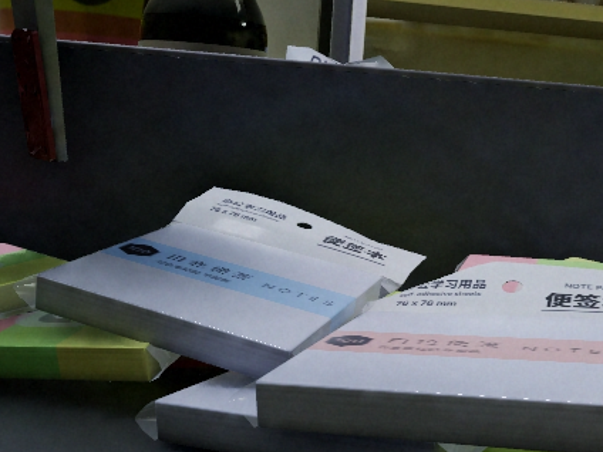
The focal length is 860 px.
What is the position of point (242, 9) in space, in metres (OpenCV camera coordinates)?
(-0.029, -0.109, 0.441)

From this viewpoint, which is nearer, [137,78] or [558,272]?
[558,272]

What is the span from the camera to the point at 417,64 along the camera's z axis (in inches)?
74.02

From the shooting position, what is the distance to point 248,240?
0.980 feet

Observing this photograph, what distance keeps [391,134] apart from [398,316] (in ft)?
0.422

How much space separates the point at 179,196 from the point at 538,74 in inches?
66.01

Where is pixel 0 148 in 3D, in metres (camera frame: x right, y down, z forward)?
(-0.118, -0.030, 0.347)

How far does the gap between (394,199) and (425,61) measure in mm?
1579

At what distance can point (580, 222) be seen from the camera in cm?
36.2

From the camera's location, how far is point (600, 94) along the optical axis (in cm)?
35.5

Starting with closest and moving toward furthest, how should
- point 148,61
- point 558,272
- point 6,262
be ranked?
point 558,272 < point 6,262 < point 148,61

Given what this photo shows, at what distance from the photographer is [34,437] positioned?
0.214 m

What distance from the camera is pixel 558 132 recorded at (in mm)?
356

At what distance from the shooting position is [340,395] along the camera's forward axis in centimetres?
17.4

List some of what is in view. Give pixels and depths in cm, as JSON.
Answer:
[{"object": "white note packet", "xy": [185, 299], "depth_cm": 23.7}]

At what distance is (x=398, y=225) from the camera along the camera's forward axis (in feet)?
1.177

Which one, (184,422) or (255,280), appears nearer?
(184,422)

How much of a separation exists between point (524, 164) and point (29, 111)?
0.195 meters
